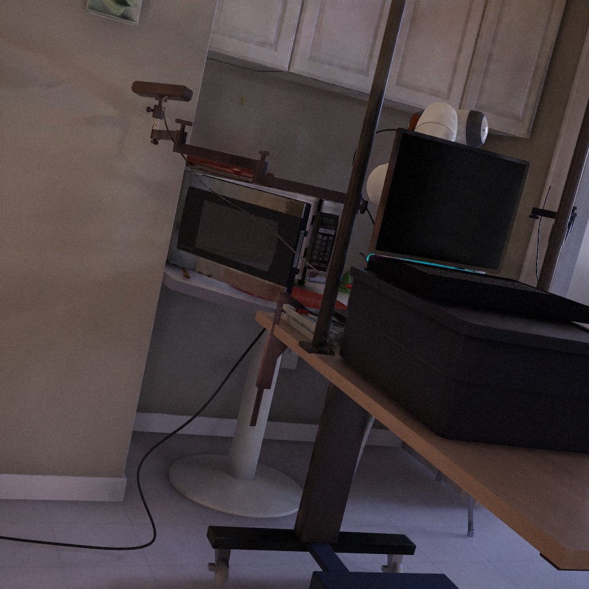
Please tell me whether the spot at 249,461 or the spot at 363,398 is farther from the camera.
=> The spot at 249,461.
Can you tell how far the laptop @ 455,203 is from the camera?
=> 5.6 feet.
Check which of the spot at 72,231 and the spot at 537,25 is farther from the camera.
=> The spot at 537,25.
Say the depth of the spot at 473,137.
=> 7.2 feet.
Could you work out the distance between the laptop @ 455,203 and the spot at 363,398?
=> 1.6 feet.
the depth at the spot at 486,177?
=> 5.7 feet.
